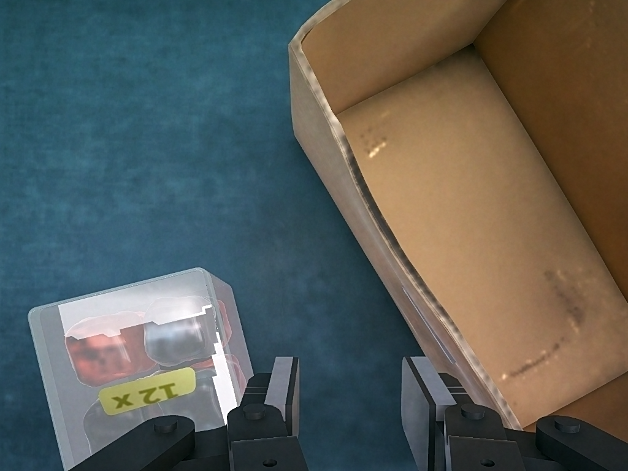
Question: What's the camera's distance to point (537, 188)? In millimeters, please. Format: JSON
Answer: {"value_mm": 356}

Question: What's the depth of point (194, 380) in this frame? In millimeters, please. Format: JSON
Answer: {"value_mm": 241}

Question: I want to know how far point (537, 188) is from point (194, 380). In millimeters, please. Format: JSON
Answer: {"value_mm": 237}

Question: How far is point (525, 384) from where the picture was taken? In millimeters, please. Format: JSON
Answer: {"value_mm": 350}

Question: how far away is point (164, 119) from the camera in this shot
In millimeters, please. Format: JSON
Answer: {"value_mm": 361}

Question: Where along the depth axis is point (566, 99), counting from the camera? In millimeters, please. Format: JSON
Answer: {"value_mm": 301}

